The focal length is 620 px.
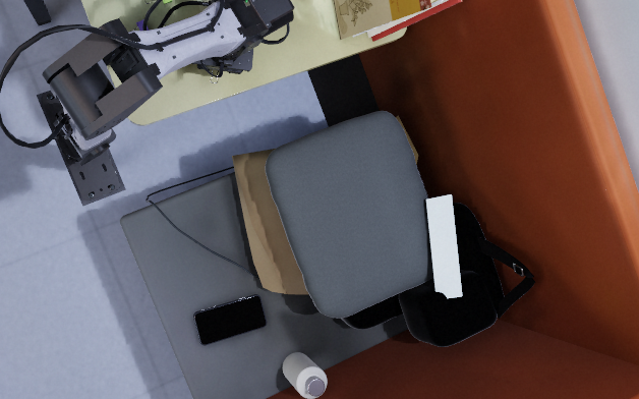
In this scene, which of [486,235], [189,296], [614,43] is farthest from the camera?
[189,296]

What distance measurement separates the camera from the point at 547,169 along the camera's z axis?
1.073 metres

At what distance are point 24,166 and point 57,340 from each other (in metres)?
0.513

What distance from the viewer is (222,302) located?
4.811 ft

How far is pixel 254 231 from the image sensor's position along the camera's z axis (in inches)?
56.87

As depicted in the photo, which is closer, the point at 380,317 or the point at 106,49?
the point at 106,49

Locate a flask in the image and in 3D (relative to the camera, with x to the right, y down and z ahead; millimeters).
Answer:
(304,376), at (-33, 389, 1370)

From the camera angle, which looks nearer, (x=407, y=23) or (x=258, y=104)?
(x=407, y=23)

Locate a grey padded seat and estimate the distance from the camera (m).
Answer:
(335, 209), 1.300 m

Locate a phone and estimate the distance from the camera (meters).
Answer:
[243, 312], 1.468 meters

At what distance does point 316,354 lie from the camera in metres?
1.532

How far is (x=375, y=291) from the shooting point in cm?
133.7

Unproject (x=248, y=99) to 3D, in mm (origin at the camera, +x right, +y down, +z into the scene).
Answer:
(-222, -314, 1939)

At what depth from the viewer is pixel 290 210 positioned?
1.291 meters

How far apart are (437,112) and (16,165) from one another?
46.99 inches

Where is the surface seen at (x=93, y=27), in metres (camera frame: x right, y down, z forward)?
(-0.236, -0.179, 0.638)

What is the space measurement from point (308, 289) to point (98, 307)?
80.8cm

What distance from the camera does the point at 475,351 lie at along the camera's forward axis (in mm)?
1332

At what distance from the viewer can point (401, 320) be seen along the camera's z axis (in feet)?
5.237

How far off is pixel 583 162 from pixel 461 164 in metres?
0.364
